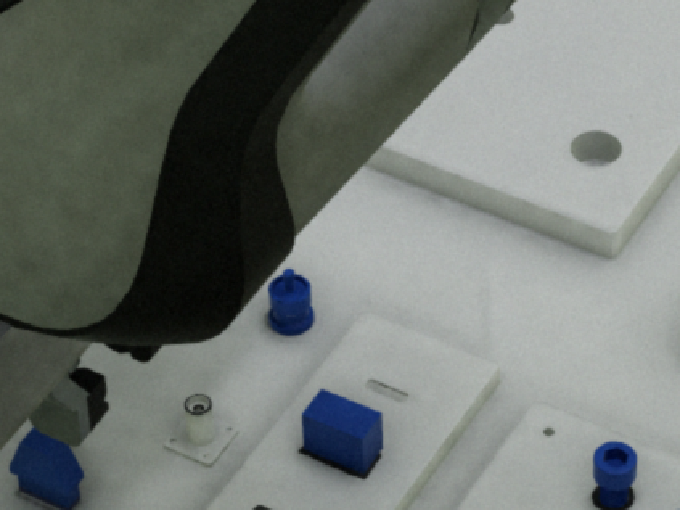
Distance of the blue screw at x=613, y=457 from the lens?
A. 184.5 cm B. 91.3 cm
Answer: B.
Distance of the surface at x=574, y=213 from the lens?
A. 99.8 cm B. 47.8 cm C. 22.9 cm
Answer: A.
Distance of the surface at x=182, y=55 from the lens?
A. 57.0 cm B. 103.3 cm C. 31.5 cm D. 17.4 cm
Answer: A.
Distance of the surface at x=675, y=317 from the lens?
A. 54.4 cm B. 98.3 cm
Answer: B.
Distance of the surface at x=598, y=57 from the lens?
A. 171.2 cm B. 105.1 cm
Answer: B.
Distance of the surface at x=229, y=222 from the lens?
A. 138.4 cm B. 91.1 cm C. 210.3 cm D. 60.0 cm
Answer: D.
